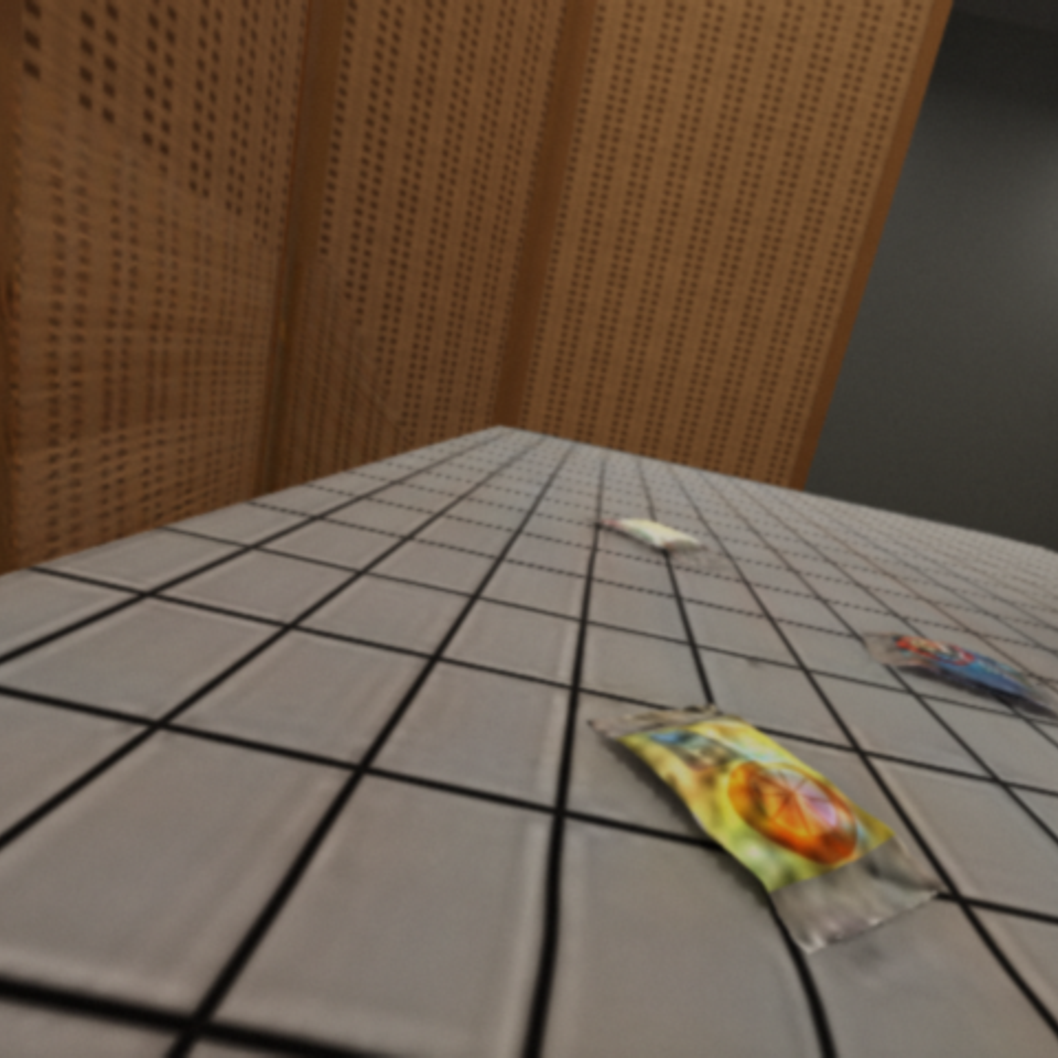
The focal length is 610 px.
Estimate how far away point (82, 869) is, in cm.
8.2
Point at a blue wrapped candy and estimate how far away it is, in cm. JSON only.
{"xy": [975, 662], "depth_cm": 22.7}
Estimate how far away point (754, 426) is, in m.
1.32
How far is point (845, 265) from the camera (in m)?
1.24
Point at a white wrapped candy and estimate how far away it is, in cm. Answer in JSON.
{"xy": [655, 536], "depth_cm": 32.3}
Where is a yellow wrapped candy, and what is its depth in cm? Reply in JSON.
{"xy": [792, 849], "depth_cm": 10.9}
